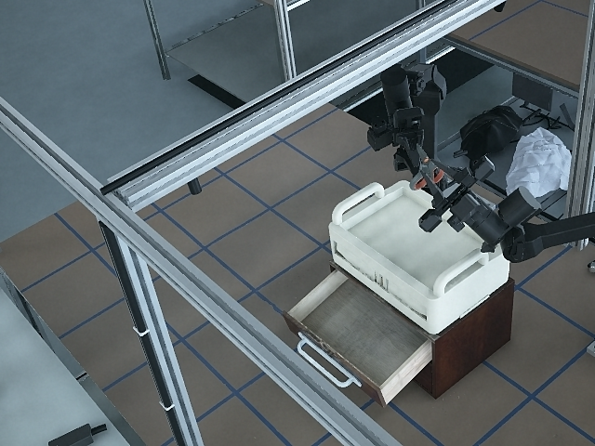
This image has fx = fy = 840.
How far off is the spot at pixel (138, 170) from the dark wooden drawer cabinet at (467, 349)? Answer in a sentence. The direct distance between the dark wooden drawer cabinet at (467, 349) and the spot at pixel (138, 170) works out to 3.3 feet.
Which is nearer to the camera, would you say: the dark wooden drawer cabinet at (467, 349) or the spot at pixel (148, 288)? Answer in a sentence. Between the dark wooden drawer cabinet at (467, 349) and the spot at pixel (148, 288), the one closer to the camera is the spot at pixel (148, 288).
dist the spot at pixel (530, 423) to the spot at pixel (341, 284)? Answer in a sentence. The straight-line distance between the spot at pixel (530, 423) and the spot at pixel (341, 284) is 1.8 feet.
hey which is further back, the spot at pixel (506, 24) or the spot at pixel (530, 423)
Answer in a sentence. Of the spot at pixel (506, 24) and the spot at pixel (530, 423), the one sitting further away is the spot at pixel (506, 24).
